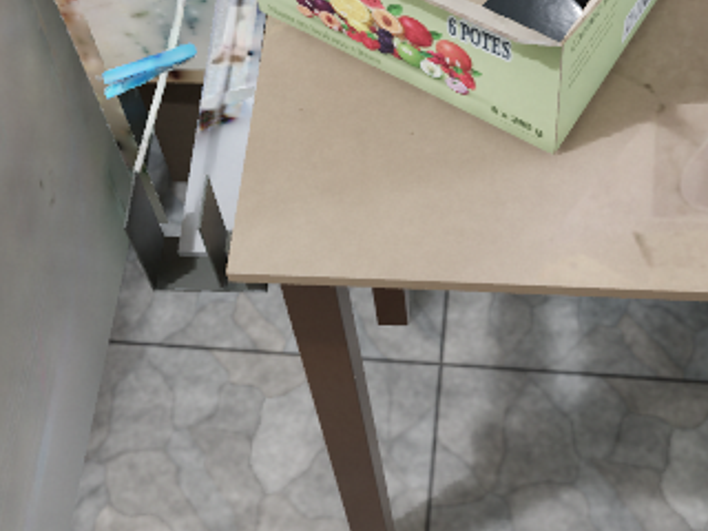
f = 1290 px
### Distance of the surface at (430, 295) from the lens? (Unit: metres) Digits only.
2.03

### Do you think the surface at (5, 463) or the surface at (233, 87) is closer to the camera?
surface at (233, 87)

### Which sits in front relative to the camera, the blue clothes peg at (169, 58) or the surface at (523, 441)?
blue clothes peg at (169, 58)

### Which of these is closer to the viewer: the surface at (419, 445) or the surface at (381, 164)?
surface at (381, 164)

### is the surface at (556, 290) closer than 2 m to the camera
yes

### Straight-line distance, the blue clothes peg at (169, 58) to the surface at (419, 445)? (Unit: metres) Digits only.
1.02

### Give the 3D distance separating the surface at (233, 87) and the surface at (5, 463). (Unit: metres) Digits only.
0.73

